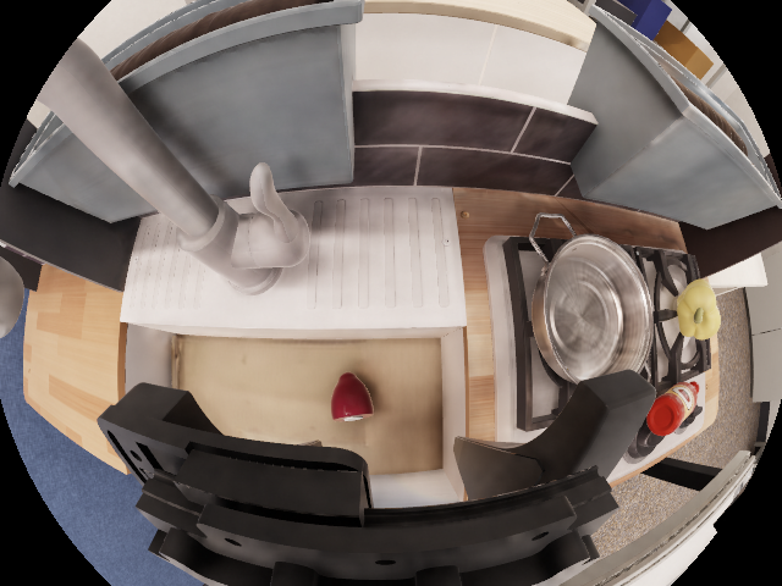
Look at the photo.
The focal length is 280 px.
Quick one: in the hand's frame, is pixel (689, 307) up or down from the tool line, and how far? 2.9 inches up
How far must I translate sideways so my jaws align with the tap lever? 2.3 inches left
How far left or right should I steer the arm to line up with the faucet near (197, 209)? 3.6 inches left
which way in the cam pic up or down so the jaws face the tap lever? up
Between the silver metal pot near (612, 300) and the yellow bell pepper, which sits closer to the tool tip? the silver metal pot
